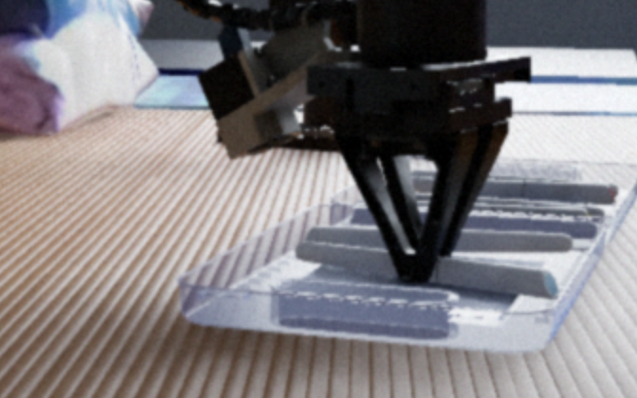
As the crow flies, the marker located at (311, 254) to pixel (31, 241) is 6 inches.
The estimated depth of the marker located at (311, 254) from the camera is 28 inches.
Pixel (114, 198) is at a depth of 36 inches.
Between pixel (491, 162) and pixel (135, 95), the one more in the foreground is pixel (491, 162).
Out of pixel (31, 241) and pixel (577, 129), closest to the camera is pixel (31, 241).
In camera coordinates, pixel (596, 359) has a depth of 22 inches.
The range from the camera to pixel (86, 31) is 51 inches.
